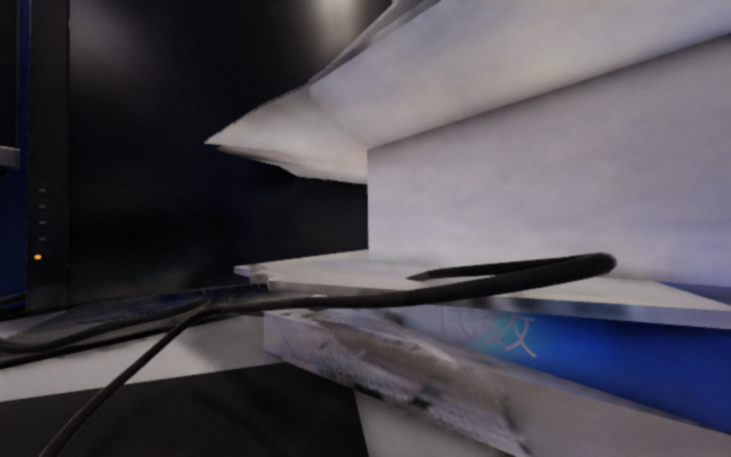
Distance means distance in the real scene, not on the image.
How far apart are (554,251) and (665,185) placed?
3.7cm

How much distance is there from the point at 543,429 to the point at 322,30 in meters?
0.409

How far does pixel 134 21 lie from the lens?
204mm

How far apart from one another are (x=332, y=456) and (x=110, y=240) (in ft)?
0.793

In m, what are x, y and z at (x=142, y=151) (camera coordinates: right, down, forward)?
(-0.201, -0.069, 0.200)

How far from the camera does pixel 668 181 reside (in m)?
0.074

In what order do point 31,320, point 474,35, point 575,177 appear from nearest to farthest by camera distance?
1. point 474,35
2. point 575,177
3. point 31,320

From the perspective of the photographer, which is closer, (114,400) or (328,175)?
(114,400)

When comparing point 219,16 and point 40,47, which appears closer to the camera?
point 40,47

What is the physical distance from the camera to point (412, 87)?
90 mm

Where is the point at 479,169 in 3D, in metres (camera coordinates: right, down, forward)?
(0.057, -0.029, 0.111)

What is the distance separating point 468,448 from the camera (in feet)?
0.242

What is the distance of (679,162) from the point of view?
73mm

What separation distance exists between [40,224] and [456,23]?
0.972 ft

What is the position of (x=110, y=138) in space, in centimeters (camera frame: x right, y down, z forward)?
(-21.9, -7.7, 19.1)

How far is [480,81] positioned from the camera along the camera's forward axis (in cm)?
8.8

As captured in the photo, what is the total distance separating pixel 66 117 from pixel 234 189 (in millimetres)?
127

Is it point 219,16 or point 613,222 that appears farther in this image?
point 219,16

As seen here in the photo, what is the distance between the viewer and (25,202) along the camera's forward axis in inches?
9.90

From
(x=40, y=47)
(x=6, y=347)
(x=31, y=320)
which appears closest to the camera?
(x=6, y=347)

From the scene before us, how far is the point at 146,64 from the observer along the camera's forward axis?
0.206 m

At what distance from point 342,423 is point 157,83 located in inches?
12.08

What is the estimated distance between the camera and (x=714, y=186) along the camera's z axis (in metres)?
0.069
